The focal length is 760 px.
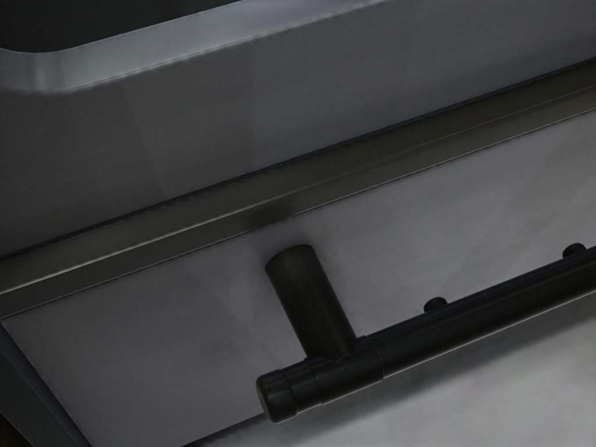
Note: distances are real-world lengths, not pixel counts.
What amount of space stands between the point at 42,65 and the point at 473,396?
0.937 feet

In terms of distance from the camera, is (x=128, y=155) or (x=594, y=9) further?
(x=594, y=9)

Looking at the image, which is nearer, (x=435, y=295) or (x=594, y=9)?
(x=594, y=9)

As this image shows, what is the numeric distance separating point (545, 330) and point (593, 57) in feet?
0.672

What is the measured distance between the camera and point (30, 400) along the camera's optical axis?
218mm

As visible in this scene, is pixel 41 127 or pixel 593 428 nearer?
pixel 41 127

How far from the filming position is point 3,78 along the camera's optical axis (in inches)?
5.43

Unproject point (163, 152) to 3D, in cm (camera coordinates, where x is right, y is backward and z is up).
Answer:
(-3.0, -17.0, 1.6)

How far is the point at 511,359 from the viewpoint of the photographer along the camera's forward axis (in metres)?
0.381

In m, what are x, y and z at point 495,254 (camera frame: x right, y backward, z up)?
(0.075, -0.288, -0.012)

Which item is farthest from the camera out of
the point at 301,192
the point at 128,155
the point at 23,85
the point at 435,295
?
the point at 435,295

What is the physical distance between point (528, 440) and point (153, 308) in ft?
0.736

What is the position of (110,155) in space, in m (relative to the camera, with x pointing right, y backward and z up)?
(-0.040, -0.164, 0.015)

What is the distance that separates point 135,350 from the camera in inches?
8.98

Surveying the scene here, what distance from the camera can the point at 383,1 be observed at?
160 mm

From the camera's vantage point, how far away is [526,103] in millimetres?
208

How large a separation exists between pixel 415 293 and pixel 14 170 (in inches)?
6.69

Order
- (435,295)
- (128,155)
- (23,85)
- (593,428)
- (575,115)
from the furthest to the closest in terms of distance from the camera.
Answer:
1. (593,428)
2. (435,295)
3. (575,115)
4. (128,155)
5. (23,85)

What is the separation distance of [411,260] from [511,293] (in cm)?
5.2

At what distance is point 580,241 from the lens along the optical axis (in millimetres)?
317

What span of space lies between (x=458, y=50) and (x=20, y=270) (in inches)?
4.61

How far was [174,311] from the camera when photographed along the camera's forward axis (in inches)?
8.59

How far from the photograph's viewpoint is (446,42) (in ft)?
0.591
